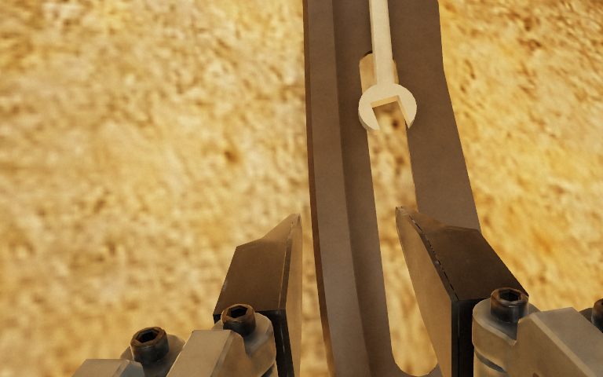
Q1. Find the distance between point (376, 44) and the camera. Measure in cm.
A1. 20.2 cm

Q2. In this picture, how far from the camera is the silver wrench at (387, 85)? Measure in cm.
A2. 19.4 cm

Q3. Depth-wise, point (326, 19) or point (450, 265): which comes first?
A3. point (450, 265)

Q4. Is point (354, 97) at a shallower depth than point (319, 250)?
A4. no

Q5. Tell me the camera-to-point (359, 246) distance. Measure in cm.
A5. 17.4 cm

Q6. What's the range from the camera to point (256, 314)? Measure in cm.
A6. 7.7 cm

